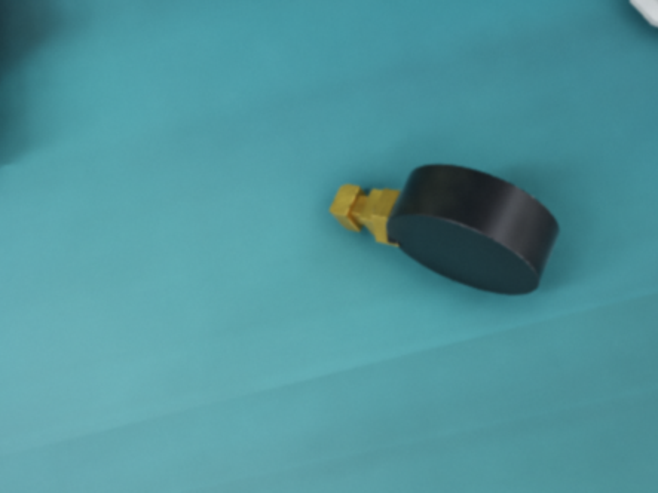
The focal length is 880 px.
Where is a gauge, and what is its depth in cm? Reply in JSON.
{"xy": [458, 226], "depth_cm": 25.1}
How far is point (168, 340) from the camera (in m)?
0.302
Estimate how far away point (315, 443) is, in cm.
28.2
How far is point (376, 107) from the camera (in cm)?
32.5
